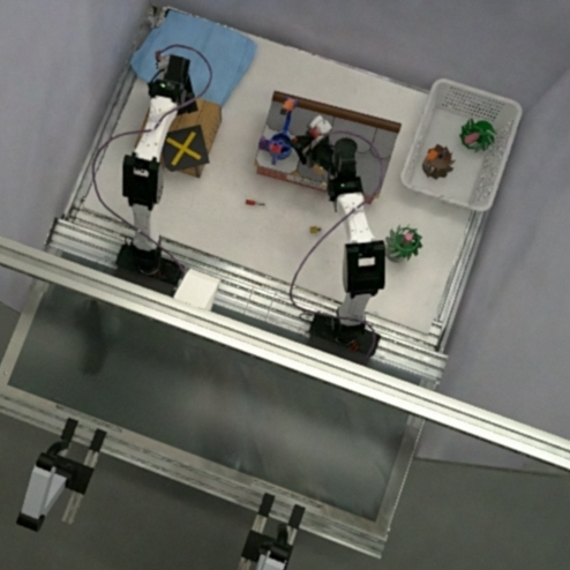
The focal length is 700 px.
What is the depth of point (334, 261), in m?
2.077
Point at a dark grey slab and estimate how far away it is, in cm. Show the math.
Position in the image: (184, 149)
Edges: (161, 154), (205, 143)
Size in pixels = √((205 - 161)² + (154 - 143)²) = 45 px
True size ≈ 13.1 cm
Depth = focal length × true size / size in pixels = 700 × 13.1 / 45 = 203.8 cm
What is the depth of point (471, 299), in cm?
199.2
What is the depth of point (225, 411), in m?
2.023
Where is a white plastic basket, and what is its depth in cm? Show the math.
Position in the image: (437, 120)
Edges: (416, 129), (506, 159)
Size in pixels = √((506 - 416)² + (159 - 129)²) = 95 px
True size ≈ 26.6 cm
Depth = focal length × true size / size in pixels = 700 × 26.6 / 95 = 196.0 cm
